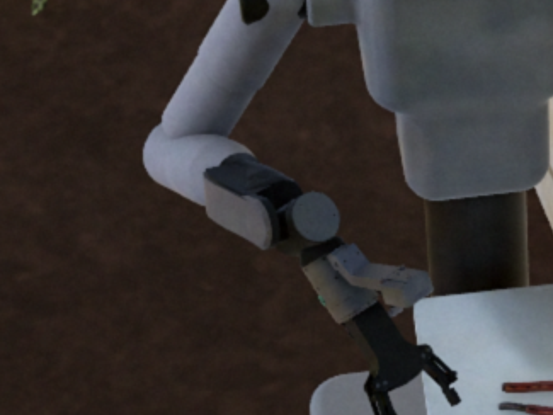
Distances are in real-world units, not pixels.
**Question:** What's the length of the vector from pixel (x=552, y=48) to pixel (x=455, y=264)? Answer in a sentence.
**Answer:** As the crow flies, pixel (x=552, y=48) to pixel (x=455, y=264) is 0.39 m.

**Question:** How far from the camera would you say pixel (x=552, y=48) is? Answer in a sentence.
**Answer:** The photo places pixel (x=552, y=48) at a depth of 2.83 m.

**Question:** What is the distance between the camera and pixel (x=320, y=2)? Answer in a sentence.
**Answer:** In camera coordinates, pixel (x=320, y=2) has a depth of 2.82 m.

**Question:** Range to pixel (x=455, y=264)? Answer in a sentence.
**Answer:** Pixel (x=455, y=264) appears at a camera distance of 3.11 m.

**Question:** How far is pixel (x=274, y=182) to pixel (x=320, y=2)? Answer in a sentence.
**Answer:** The distance from pixel (x=274, y=182) to pixel (x=320, y=2) is 0.22 m.

**Question:** Measure how far pixel (x=240, y=14) and pixel (x=339, y=390) are from each other. Answer in a sentence.
**Answer:** Between pixel (x=240, y=14) and pixel (x=339, y=390), the distance is 0.98 m.

